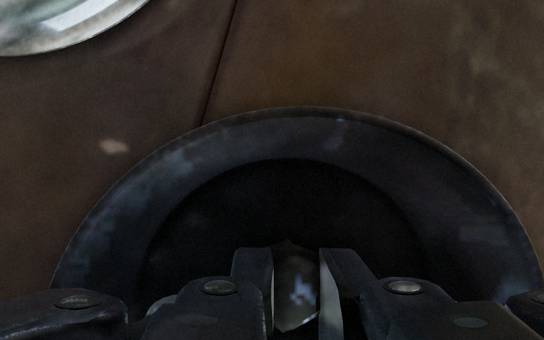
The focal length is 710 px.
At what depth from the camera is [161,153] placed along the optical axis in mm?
116

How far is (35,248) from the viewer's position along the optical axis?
0.515 ft

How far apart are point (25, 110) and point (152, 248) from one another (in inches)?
1.62

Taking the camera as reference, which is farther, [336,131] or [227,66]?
[227,66]

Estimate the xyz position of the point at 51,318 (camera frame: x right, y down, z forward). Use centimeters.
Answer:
(-2.6, 1.8, 8.4)

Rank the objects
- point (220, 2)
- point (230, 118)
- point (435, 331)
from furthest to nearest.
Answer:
point (220, 2), point (230, 118), point (435, 331)

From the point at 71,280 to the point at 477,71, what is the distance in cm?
9.6

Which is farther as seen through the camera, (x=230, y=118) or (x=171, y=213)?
(x=171, y=213)

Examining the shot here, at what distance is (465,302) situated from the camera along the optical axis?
7.4cm

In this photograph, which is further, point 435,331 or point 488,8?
point 488,8

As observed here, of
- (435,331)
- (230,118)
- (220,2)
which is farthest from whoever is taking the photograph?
(220,2)

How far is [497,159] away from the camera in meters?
0.157

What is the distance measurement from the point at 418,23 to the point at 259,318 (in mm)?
102

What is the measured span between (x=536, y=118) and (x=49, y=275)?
11.3 centimetres

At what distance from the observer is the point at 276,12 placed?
0.154m

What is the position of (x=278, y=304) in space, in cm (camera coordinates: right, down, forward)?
(0.1, 2.6, 13.6)

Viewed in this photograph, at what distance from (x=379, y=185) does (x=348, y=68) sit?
1.04 inches

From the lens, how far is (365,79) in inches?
6.12

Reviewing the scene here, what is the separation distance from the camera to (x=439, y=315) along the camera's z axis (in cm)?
6.9

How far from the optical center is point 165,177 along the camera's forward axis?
12.8cm

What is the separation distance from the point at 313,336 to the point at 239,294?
69 mm

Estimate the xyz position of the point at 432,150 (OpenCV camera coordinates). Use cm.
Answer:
(2.6, -0.3, 11.7)

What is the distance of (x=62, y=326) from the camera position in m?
0.083
